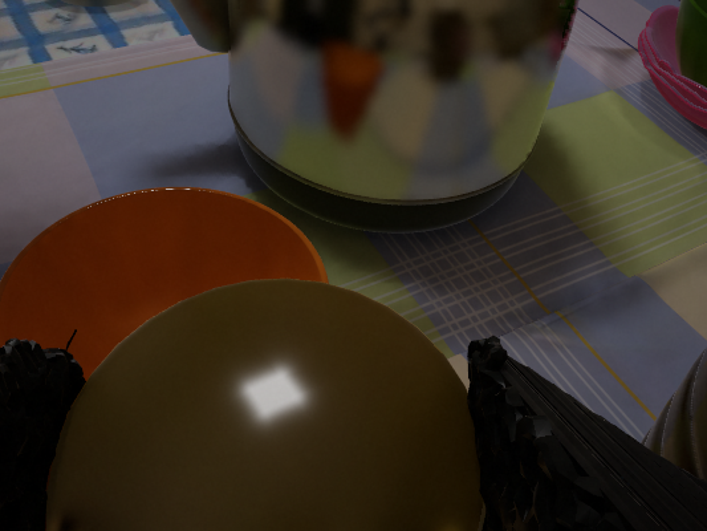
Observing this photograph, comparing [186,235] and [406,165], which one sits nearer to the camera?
[186,235]

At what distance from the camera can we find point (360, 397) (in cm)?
8.0

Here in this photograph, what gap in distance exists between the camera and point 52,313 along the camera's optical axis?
0.35m

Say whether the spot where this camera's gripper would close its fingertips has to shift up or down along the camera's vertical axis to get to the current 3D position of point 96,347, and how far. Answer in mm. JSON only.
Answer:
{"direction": "down", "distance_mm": 28}

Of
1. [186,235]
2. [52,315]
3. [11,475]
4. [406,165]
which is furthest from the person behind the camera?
[406,165]

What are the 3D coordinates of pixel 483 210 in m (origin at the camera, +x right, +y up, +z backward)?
(0.091, 0.038, -0.482)

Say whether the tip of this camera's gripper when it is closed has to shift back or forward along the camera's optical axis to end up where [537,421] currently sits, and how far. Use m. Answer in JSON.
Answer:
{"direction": "back", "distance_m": 0.029}

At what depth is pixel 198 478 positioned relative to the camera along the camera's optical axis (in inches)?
2.93

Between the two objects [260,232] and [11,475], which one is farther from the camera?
[260,232]

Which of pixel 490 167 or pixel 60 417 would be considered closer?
pixel 60 417

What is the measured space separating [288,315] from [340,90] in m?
0.32

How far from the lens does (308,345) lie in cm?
8.4

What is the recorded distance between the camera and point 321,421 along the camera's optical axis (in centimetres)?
7.9

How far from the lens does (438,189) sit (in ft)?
1.43

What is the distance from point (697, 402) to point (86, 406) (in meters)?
0.17

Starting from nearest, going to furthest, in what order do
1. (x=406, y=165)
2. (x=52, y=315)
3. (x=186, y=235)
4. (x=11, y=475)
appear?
(x=11, y=475)
(x=52, y=315)
(x=186, y=235)
(x=406, y=165)

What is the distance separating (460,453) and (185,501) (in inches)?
1.19

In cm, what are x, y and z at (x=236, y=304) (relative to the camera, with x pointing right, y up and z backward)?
(-1.5, -0.5, -8.8)

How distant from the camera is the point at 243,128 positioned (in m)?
0.47

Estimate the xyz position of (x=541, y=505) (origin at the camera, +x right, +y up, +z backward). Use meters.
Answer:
(0.014, -0.018, -0.053)

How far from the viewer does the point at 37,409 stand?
74 mm

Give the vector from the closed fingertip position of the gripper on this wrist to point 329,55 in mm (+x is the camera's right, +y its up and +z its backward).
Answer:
(-3, 129, -289)

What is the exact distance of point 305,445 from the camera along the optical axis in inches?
3.03

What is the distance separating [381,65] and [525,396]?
32.8cm

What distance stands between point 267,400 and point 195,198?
303mm

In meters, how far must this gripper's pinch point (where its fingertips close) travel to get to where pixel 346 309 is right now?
0.01

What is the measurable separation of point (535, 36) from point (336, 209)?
159 mm
